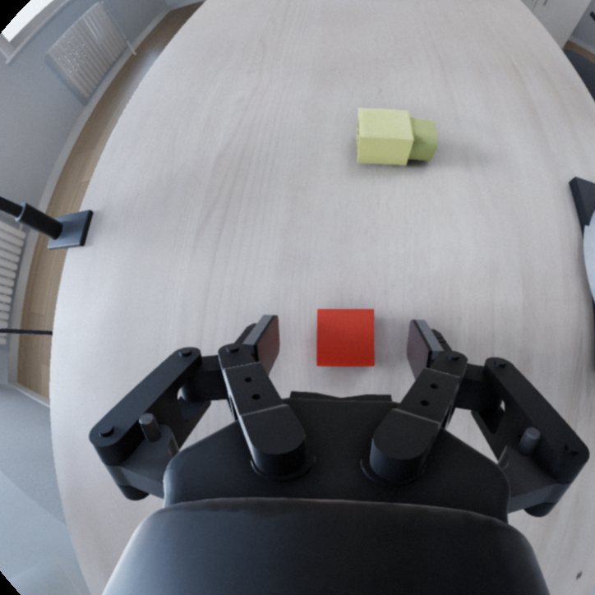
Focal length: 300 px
the red cube located at (348, 330) width, estimated: 3cm
distance from camera to the yellow-green hollow block located at (400, 140): 18cm
